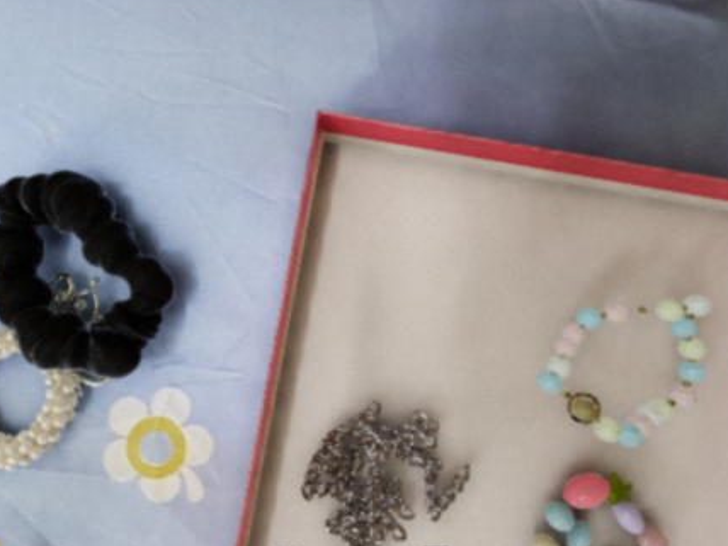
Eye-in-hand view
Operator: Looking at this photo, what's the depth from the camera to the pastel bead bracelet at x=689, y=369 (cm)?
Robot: Approx. 18.0 centimeters.
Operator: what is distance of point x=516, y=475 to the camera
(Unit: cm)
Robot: Approx. 18.2 centimeters.
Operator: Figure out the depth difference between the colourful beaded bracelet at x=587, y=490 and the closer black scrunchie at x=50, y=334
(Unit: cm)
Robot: Approx. 3.2 centimeters.
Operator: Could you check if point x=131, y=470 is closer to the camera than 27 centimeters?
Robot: Yes.
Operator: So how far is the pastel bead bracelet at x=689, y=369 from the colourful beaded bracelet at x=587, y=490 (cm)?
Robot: Approx. 6.3 centimeters.
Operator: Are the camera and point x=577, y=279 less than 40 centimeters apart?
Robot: Yes.
